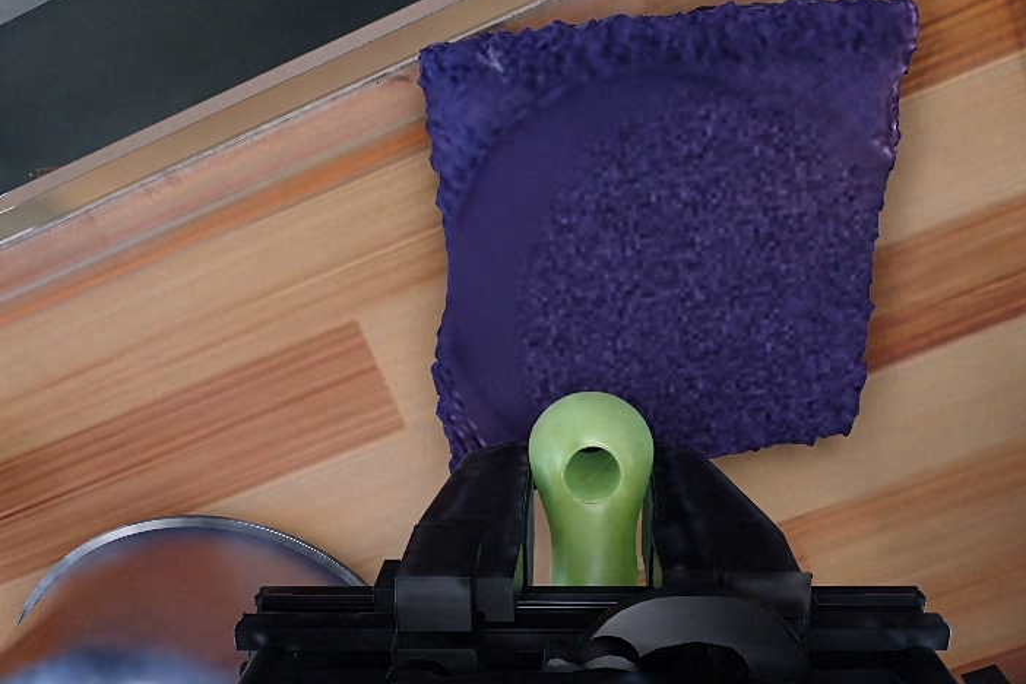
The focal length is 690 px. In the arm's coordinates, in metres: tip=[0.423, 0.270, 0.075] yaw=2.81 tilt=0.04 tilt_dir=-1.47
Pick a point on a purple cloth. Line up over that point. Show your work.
Purple cloth: pixel (586, 180)
Going straight down, the gripper lands at: (586, 456)
Error right in the picture ≈ -0.001 m
Error up in the picture ≈ 0.063 m
Picture right, in the arm's axes = (cos(yaw), sin(yaw)) = (cos(2.81), sin(2.81)) = (-0.946, 0.326)
Picture up, in the arm's axes = (-sin(yaw), cos(yaw)) = (-0.326, -0.946)
Move = error right × picture right + error up × picture up = -0.001 × (-0.946, 0.326) + 0.063 × (-0.326, -0.946) = (-0.020, -0.060) m
Target = tip + move = (0.423, 0.270) + (-0.020, -0.060) = (0.403, 0.210) m
Length of the move = √((-0.020)² + (-0.060)²) = 0.063 m
Already lined up (within 0.02 m)? 0.063 ≥ 0.02, so no
